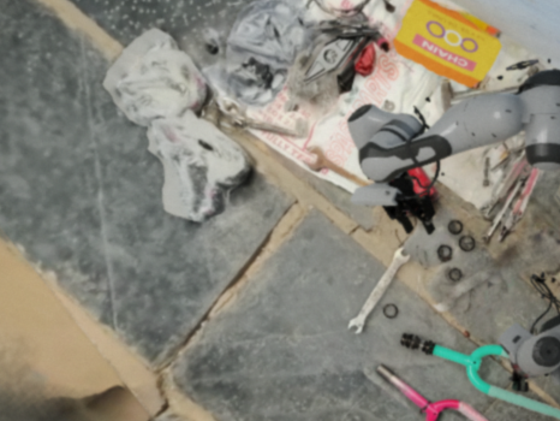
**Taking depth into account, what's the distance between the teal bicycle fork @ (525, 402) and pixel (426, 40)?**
It's about 0.97 meters.

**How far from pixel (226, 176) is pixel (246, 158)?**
Estimated: 0.08 meters.

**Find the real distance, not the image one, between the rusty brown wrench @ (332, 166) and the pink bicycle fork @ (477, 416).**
Looks like 0.74 meters.

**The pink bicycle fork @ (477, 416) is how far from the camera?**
Looks like 4.37 meters.

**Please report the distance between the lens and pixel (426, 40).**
About 4.51 meters.

